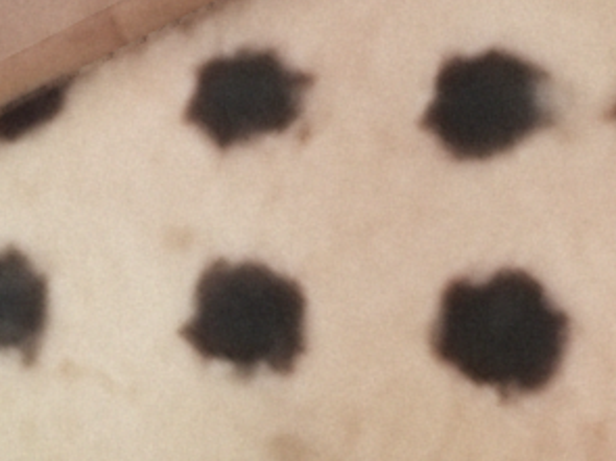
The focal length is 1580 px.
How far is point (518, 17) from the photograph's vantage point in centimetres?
21.4

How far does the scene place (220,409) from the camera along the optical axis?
7.69 inches

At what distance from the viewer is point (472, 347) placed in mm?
198

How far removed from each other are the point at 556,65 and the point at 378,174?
28 mm

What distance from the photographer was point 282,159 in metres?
0.21

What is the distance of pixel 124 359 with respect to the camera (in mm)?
198

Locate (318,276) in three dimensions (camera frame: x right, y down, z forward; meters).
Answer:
(0.001, 0.006, 0.202)

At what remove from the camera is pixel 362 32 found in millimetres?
214

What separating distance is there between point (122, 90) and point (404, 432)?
60 millimetres

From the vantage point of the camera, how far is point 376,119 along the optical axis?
20.9cm

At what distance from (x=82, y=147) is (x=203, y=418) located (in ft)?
0.13

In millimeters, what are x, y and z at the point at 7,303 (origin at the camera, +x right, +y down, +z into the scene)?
(-39, 9, 201)

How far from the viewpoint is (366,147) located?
8.19 inches

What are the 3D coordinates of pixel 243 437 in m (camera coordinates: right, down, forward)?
(-0.008, 0.025, 0.194)

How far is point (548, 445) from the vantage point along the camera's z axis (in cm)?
19.4

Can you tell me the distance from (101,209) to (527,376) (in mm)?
58
